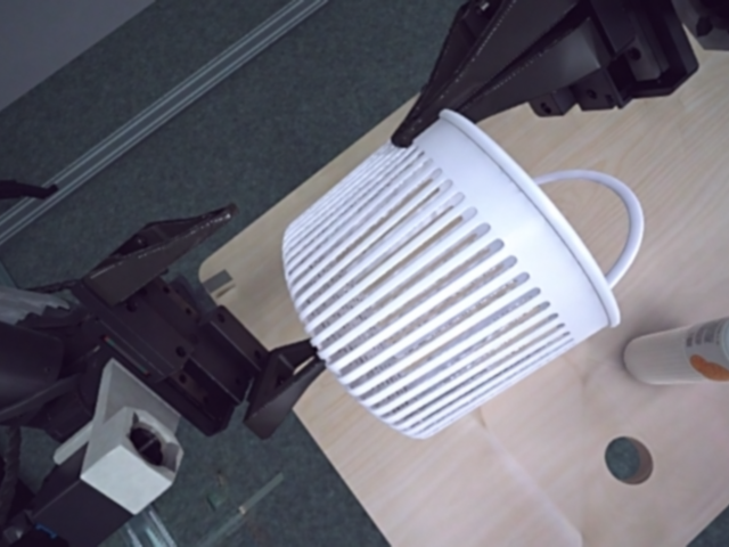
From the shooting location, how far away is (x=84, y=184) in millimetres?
1359

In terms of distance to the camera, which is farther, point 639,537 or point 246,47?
point 246,47

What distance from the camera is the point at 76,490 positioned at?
159 millimetres

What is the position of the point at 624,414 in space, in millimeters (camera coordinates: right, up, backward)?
(293, -159, -502)

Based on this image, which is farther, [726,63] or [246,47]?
[246,47]

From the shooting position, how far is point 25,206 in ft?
4.389

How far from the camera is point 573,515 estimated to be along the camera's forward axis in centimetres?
47.7

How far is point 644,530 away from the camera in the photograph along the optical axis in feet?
1.543

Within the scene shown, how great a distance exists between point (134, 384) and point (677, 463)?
55.2 cm

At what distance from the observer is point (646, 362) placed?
18.52 inches

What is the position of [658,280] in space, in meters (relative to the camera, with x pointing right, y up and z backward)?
(0.356, -0.009, -0.540)

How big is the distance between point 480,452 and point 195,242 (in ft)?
1.397

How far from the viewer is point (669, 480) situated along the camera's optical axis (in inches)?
18.97

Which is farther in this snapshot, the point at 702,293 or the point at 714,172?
the point at 714,172

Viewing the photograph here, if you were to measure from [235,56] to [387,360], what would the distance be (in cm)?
152.5

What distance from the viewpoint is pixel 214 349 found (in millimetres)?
268

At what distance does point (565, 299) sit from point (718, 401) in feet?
1.664

